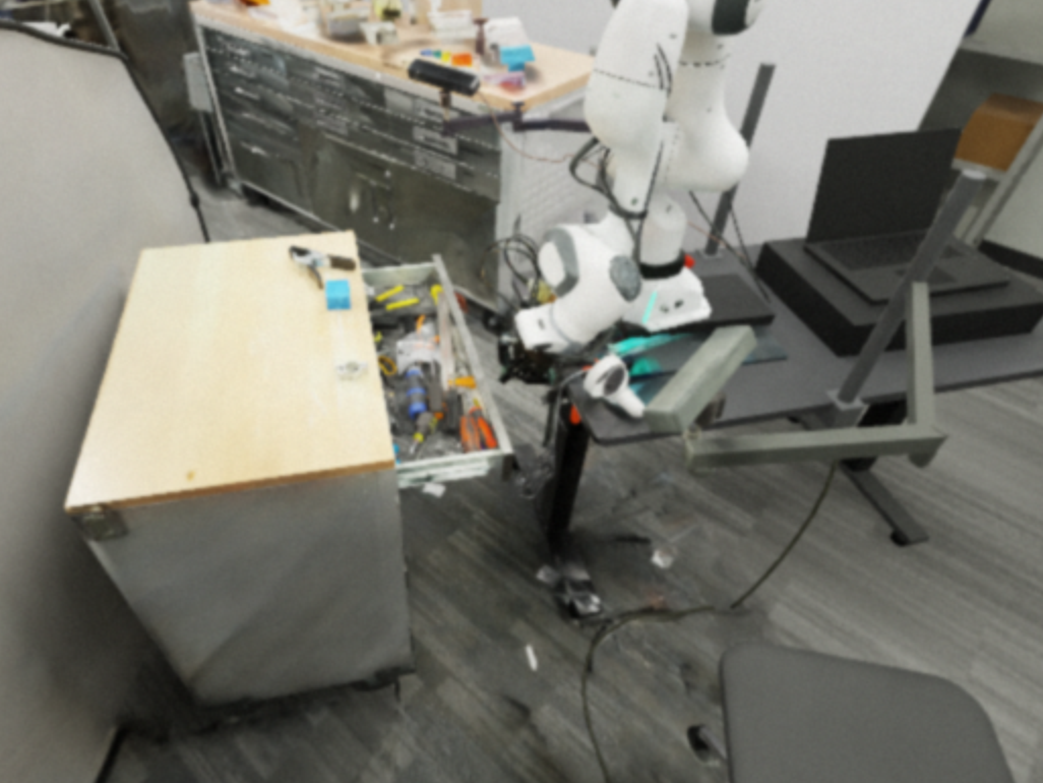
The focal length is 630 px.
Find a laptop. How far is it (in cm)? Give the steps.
Position in the image: (883, 212)
Edge pixels: (847, 286), (896, 132)
Apparent span = √((896 − 847)² + (286 − 132)²) = 162 px
Actual span ≈ 37.3 cm
Depth = focal length × actual span ÷ apparent span = 630 × 37.3 ÷ 162 = 145.1 cm
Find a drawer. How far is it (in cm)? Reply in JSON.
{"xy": [440, 472], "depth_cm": 104.4}
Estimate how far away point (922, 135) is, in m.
1.421
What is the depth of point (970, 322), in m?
1.351
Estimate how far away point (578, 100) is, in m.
2.032
